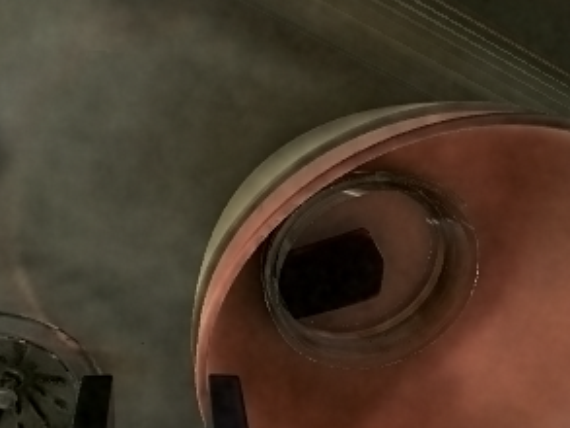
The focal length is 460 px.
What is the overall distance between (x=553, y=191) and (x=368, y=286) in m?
0.07

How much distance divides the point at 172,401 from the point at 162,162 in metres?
0.14

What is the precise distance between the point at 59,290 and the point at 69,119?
0.09 metres

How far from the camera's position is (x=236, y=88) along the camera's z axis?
0.19 meters

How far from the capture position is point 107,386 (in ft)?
0.30

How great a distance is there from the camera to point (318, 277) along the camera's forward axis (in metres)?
0.20

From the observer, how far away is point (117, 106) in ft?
0.60

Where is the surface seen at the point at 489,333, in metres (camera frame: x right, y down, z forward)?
(0.078, 0.050, 0.224)

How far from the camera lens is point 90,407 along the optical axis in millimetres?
88

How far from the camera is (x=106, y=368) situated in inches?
9.37

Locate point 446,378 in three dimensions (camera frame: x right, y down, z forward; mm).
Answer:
(63, 70, 224)

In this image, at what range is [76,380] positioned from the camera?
23.8 centimetres

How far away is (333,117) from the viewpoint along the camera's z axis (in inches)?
8.26

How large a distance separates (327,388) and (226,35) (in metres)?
0.16

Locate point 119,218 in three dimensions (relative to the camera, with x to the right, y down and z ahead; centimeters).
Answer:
(-7.9, 0.2, 20.4)

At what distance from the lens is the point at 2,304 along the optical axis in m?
0.21

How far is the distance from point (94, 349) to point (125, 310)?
3.3cm

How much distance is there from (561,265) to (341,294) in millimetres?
77
